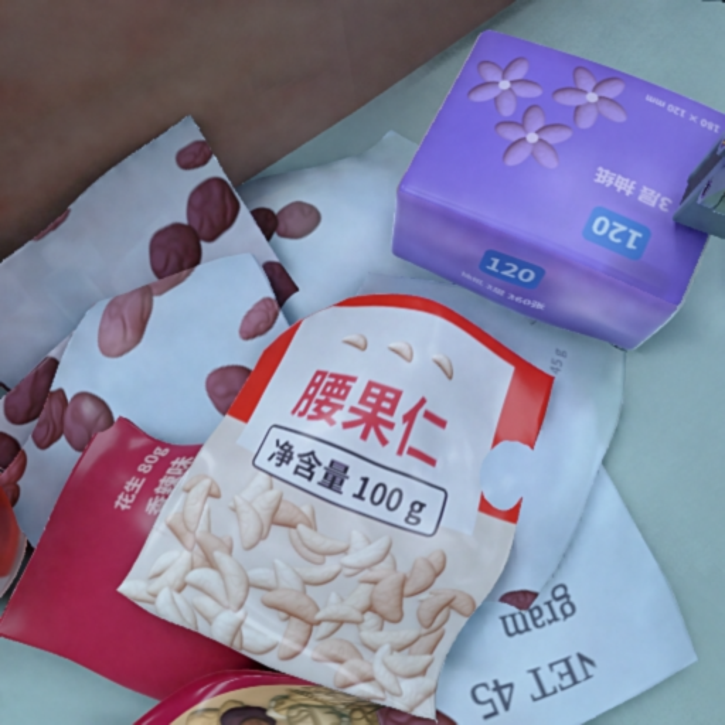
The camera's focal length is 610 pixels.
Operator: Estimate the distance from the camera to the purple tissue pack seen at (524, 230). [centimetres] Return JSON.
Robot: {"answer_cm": 25}
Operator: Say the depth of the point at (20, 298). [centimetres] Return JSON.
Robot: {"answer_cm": 29}
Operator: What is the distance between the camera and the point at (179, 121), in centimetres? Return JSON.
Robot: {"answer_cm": 29}
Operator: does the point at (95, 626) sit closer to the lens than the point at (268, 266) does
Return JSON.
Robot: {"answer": true}
